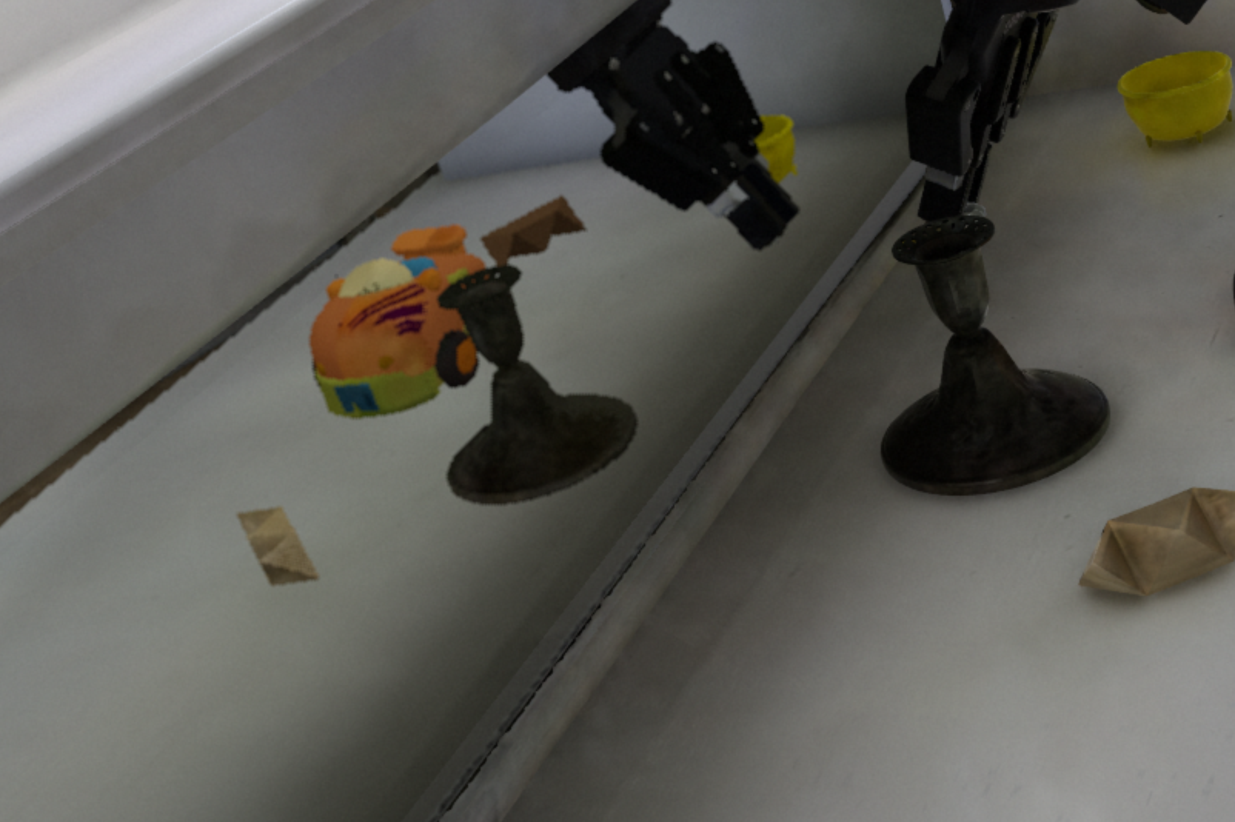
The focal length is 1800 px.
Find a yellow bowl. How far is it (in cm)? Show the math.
Location: (1203, 96)
Edge pixels: (1124, 103), (1231, 93)
Span in the image = √((1231 - 1124)² + (103 - 93)²) = 107 px
Actual span ≈ 5.4 cm
Depth = focal length · actual span / span in the image = 1800 · 5.4 / 107 = 90.8 cm
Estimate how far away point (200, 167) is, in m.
0.53
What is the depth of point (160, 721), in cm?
50.8
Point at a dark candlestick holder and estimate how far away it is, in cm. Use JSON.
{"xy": [938, 445], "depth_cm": 73.2}
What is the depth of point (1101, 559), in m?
0.61
